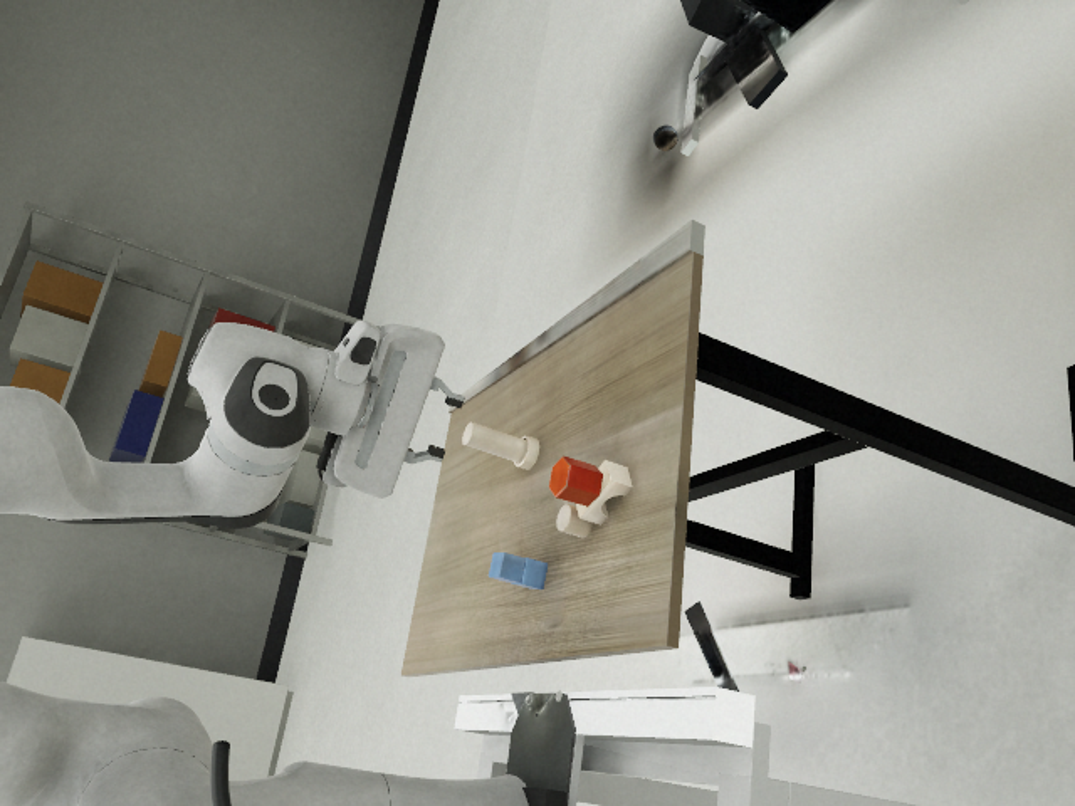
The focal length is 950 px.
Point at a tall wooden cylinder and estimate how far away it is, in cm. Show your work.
Pixel: (474, 432)
Edge pixels: (463, 432), (527, 453)
Size in the image = sqrt((527 - 463)^2 + (453 - 432)^2) = 67 px
Physical size: about 8.2 cm
Depth = focal length * physical size / size in the image = 950 * 8.2 / 67 = 116.3 cm
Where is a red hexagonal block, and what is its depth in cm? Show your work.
Pixel: (582, 491)
Edge pixels: (551, 474), (601, 488)
Size in the image = sqrt((601 - 551)^2 + (488 - 474)^2) = 52 px
Physical size: about 5.2 cm
Depth = focal length * physical size / size in the image = 950 * 5.2 / 52 = 95.0 cm
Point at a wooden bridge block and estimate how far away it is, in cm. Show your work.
Pixel: (612, 477)
Edge pixels: (588, 521), (622, 465)
Size in the image = sqrt((622 - 588)^2 + (521 - 465)^2) = 66 px
Physical size: about 6.8 cm
Depth = focal length * physical size / size in the image = 950 * 6.8 / 66 = 97.9 cm
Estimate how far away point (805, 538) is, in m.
1.727
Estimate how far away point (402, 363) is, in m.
1.073
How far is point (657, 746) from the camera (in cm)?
86.0
